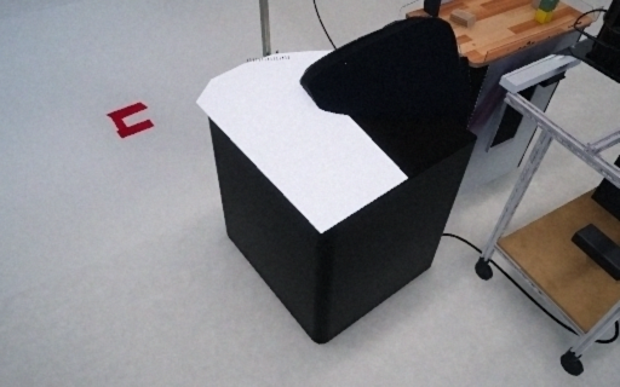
Seen from the camera, the spot at pixel column 606, row 52 lies at a depth of 100.6 cm.
Measured in 3D, the distance from the black box located at column 297, row 182 to the spot at pixel column 521, row 256 is 63.1 cm.
The distance between the lens and the spot at pixel column 537, row 24 is 120.8 cm.
From the spot at pixel column 537, row 24 to the spot at pixel column 326, row 110 it is 59.4 cm.
The distance from the camera to the black box located at column 297, row 182 comes out to 92.1 cm.
The photo places the spot at pixel column 587, row 223 at a depth of 127.1 cm.
In camera coordinates, the spot at pixel column 290, row 109 has a depth of 105.9 cm.
